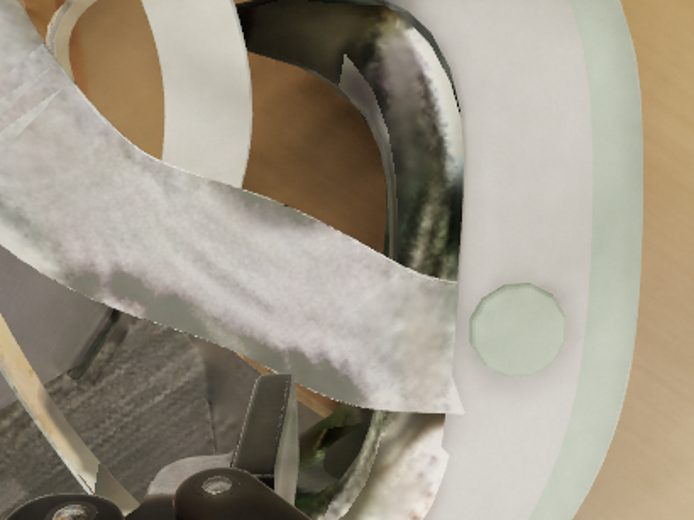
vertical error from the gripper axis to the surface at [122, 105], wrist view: up 4.7 cm
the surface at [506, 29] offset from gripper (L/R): right 0.7 cm
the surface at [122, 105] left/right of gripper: left
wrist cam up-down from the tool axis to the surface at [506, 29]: up 7.2 cm
